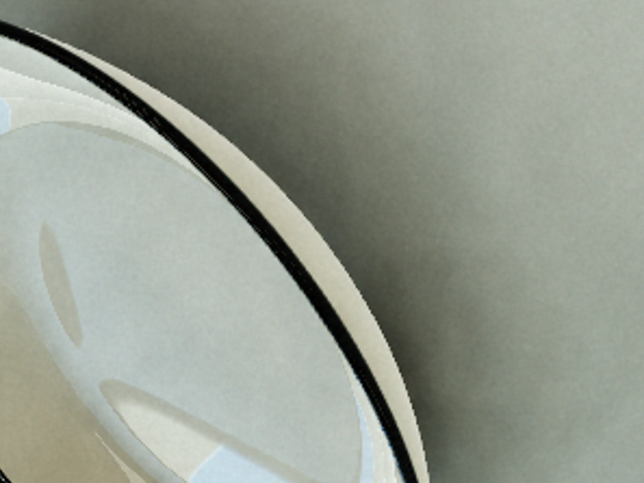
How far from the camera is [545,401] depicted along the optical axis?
0.450 feet

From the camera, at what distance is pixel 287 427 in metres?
0.181

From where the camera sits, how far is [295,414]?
17.6 cm

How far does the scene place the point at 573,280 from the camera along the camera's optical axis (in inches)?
4.77

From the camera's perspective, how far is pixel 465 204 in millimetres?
129

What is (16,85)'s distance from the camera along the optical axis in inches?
6.71

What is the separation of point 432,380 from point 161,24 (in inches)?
3.70

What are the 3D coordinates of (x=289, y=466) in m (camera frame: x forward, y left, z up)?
(0.189, 0.008, -0.059)

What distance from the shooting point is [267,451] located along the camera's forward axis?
192mm

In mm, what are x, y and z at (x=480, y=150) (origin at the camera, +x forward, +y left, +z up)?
(122, -28, 16)

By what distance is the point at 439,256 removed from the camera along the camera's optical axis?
0.454 ft

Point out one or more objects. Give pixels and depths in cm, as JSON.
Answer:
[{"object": "white plate", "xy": [7, 258], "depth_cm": 22.7}]
